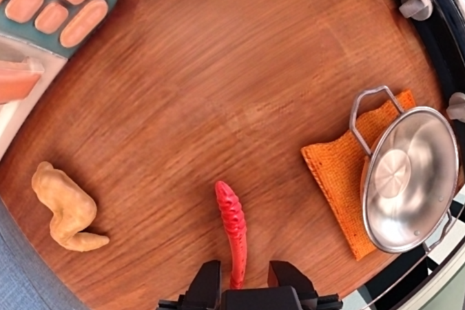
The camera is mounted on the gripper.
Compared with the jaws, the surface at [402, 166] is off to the right.
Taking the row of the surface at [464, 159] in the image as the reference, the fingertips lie below it.
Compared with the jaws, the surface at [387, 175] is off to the right.
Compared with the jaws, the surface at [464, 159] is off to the right.
